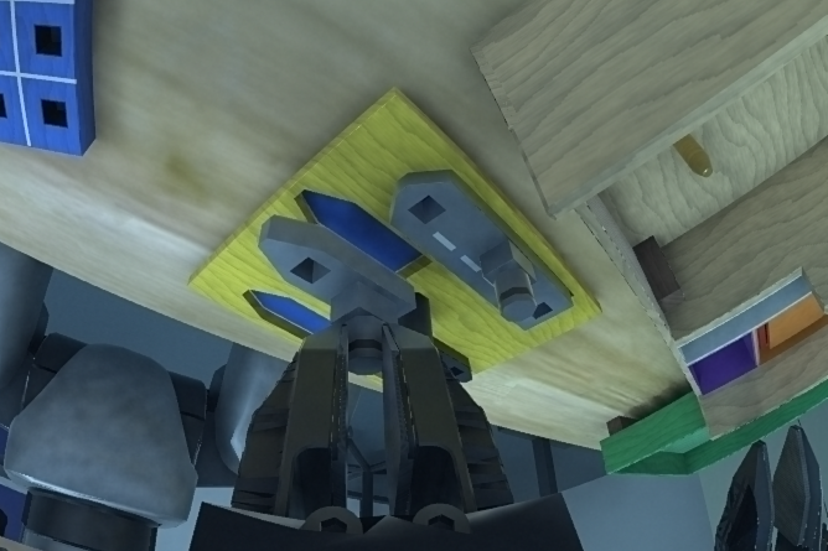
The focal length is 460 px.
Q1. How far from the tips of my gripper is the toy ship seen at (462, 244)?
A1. around 4.0 cm

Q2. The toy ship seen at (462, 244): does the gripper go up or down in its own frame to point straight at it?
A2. up

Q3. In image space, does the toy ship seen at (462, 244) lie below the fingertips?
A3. no

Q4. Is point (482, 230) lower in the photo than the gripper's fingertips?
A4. no

